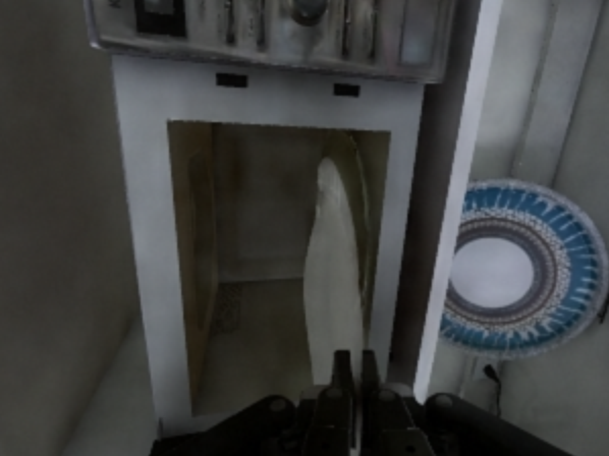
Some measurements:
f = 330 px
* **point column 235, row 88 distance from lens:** 26.8 centimetres
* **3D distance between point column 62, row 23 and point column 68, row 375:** 40.4 centimetres
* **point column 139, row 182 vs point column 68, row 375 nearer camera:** Point column 139, row 182
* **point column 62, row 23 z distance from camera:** 39.9 centimetres
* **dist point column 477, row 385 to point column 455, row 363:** 10.9 centimetres
